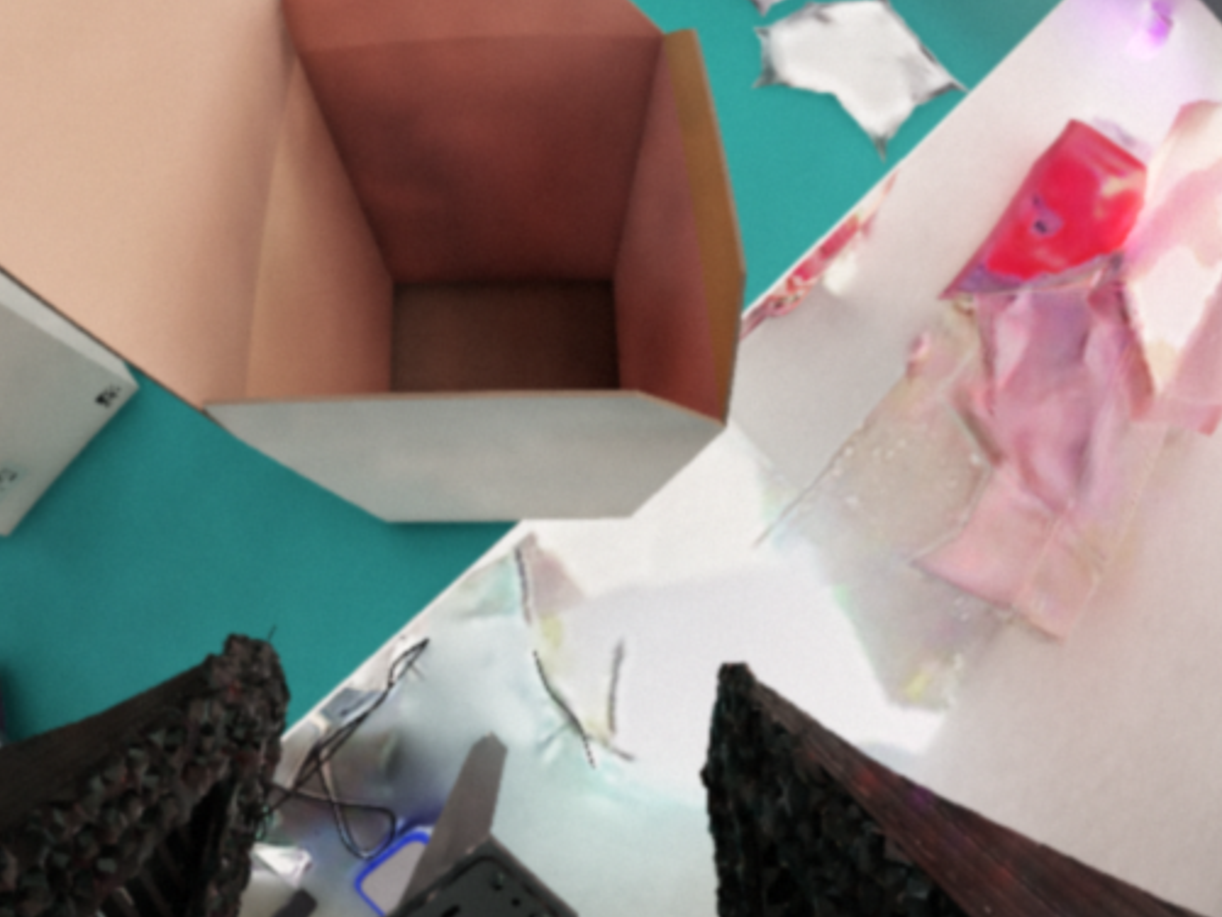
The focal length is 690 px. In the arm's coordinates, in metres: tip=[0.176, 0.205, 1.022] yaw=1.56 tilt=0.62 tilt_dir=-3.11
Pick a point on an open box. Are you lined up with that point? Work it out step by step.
Open box: at (525, 140)
Spot straight below the gripper: (534, 608)
Offset right in the picture ≈ -0.012 m
Offset up in the picture ≈ 0.223 m
Picture right, in the arm's axes = (cos(yaw), sin(yaw)) = (cos(1.56), sin(1.56)) = (0.011, 1.000)
Picture up, in the arm's axes = (-sin(yaw), cos(yaw)) = (-1.000, 0.011)
Move = offset right · picture right + offset up · picture up = -0.012 · (0.011, 1.000) + 0.223 · (-1.000, 0.011) = (-0.223, -0.010) m
New position = tip + move = (0.176, 0.205) + (-0.223, -0.010) = (-0.047, 0.195) m
Distance to move = √((-0.223)² + (-0.010)²) = 0.223 m
Lined up (within 0.02 m)? 0.223 ≥ 0.02, so no
